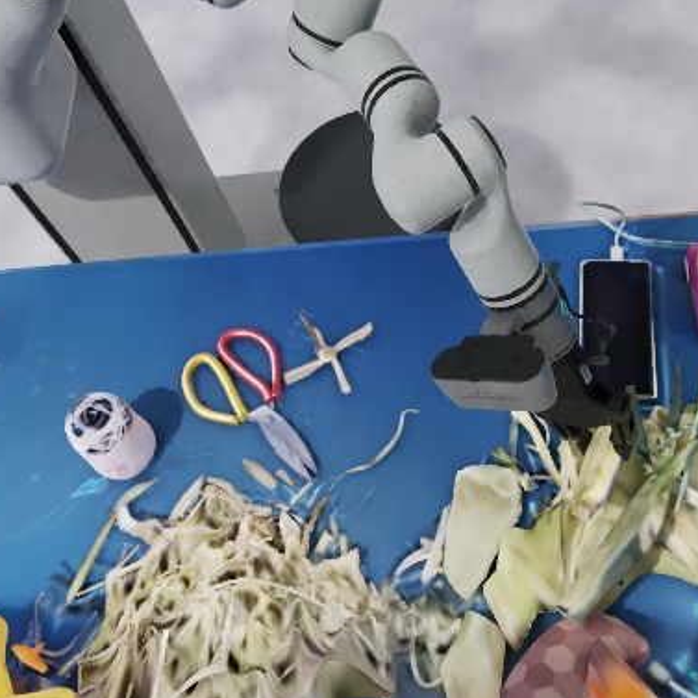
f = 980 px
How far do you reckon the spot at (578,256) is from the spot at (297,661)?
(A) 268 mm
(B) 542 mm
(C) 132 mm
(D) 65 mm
(B)
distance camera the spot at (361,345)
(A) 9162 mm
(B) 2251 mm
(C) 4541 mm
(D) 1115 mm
(D)
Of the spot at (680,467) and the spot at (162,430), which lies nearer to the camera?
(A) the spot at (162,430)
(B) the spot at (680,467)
(B)
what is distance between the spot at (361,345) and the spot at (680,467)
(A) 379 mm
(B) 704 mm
(A)
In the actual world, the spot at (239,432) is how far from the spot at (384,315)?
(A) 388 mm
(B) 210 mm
(B)
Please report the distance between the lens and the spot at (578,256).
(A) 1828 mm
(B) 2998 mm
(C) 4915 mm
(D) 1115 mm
(D)
